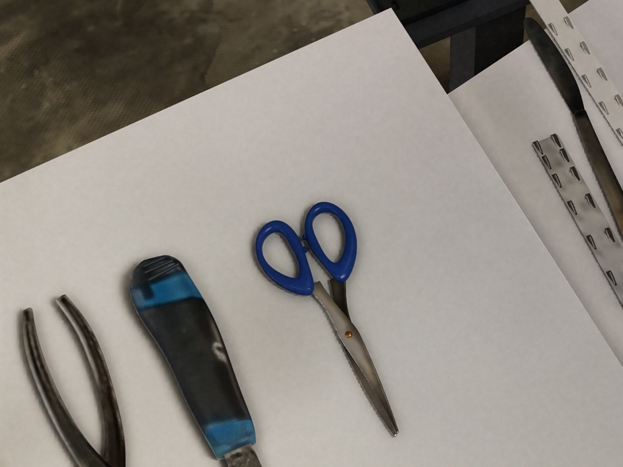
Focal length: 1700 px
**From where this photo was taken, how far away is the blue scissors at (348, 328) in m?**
1.089

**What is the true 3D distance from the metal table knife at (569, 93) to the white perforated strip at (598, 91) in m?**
0.020

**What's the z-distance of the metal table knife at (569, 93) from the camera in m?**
1.187

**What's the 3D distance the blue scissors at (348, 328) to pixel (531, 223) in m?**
0.152

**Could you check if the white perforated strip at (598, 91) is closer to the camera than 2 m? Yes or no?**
Yes.

